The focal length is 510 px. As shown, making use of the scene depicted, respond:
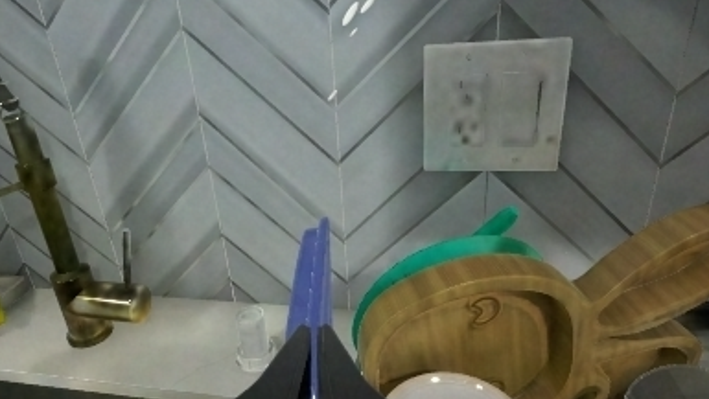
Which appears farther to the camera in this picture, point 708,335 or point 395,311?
point 708,335

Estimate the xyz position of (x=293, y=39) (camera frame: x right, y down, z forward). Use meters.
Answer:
(-0.058, -0.151, 0.475)

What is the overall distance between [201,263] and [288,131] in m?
0.213

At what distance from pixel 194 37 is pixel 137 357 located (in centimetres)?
34.9

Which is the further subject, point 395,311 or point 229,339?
point 229,339

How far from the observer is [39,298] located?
0.650 metres

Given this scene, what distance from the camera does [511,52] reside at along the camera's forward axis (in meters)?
0.449

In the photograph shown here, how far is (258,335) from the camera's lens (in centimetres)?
51.3

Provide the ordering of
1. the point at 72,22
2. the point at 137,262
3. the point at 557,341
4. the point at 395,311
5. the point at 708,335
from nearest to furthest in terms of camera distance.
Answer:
the point at 395,311, the point at 557,341, the point at 708,335, the point at 72,22, the point at 137,262

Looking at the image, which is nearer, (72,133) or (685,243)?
(685,243)

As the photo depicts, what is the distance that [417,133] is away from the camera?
499 mm

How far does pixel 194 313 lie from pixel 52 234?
7.36 inches

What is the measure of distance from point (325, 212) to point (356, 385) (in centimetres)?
48.2

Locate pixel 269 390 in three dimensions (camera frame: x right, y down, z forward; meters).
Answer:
(-0.012, 0.027, 0.070)

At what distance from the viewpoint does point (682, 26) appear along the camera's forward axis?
16.90 inches

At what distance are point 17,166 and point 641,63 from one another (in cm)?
58.1

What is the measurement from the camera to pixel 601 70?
45.2 centimetres

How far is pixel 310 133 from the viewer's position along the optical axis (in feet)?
1.689

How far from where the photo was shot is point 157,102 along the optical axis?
0.523m

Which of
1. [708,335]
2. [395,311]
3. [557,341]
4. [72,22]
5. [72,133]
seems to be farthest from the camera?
[72,133]

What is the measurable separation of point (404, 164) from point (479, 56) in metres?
0.125

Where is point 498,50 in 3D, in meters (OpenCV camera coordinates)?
(0.123, -0.129, 0.450)

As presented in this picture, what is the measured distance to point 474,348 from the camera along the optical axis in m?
0.327
